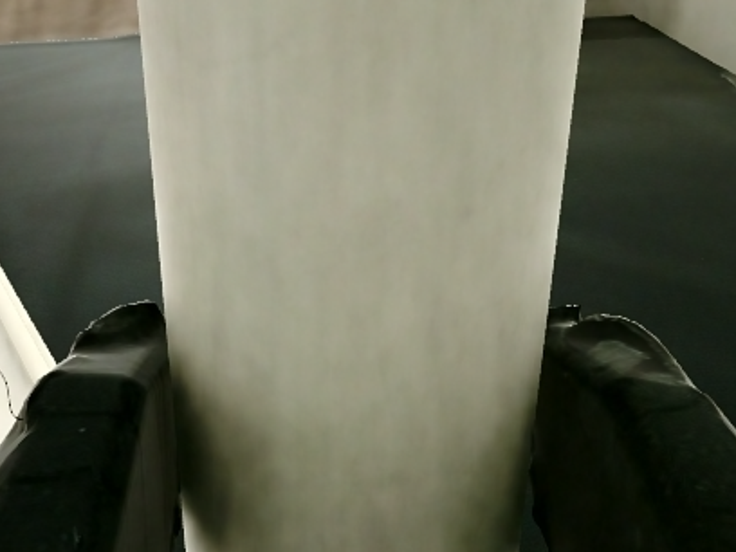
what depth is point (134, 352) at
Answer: roughly 3.4 inches
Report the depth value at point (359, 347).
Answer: roughly 2.9 inches
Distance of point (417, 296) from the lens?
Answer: roughly 2.8 inches
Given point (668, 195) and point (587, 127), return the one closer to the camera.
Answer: point (668, 195)
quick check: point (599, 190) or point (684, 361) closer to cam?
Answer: point (684, 361)
